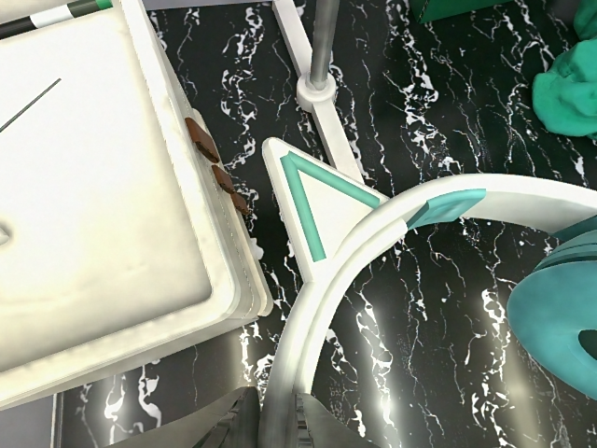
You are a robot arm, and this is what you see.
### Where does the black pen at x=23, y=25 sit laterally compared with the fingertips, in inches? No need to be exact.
It comes to 8 inches left.

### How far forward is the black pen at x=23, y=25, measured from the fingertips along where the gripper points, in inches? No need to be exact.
That'd be 9 inches.

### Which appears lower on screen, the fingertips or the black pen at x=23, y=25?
In the camera image, the fingertips appear lower than the black pen at x=23, y=25.

